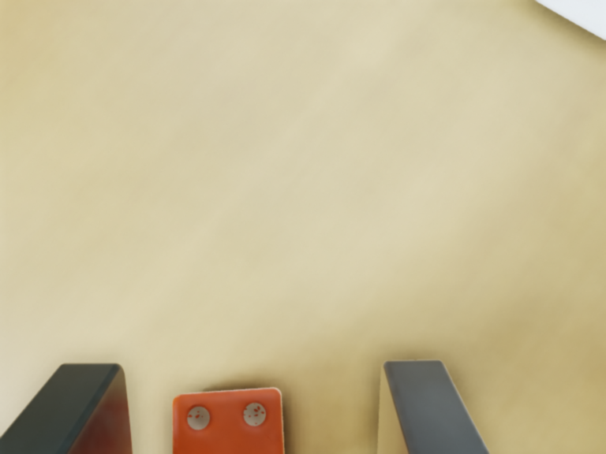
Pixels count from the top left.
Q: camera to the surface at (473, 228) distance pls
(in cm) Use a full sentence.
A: Along the camera's viewing axis, the surface at (473, 228) is 9.8 cm out.
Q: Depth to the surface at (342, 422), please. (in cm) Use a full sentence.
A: Seen from the camera, the surface at (342, 422) lies at a depth of 9.0 cm.
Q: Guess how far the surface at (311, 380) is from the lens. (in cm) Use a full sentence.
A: The estimated depth of the surface at (311, 380) from the camera is 9.1 cm.
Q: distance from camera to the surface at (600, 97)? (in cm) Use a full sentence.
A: The camera is separated from the surface at (600, 97) by 10.6 cm.
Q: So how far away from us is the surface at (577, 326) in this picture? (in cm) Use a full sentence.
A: The camera sees the surface at (577, 326) at a depth of 9.5 cm.
